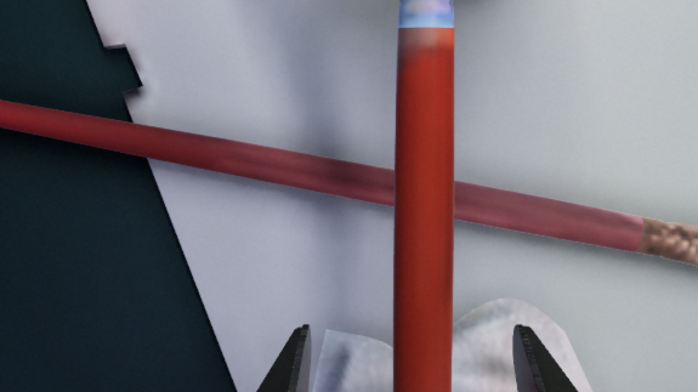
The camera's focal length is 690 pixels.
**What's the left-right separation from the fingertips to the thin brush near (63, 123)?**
2.9 in left

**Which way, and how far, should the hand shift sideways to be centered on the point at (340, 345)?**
0.6 in left

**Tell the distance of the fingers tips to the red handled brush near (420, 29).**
approx. 2.0 in

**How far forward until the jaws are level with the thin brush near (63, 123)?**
approx. 1.9 in

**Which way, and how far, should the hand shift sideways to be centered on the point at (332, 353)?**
0.7 in left

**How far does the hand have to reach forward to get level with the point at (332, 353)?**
approx. 1.0 in

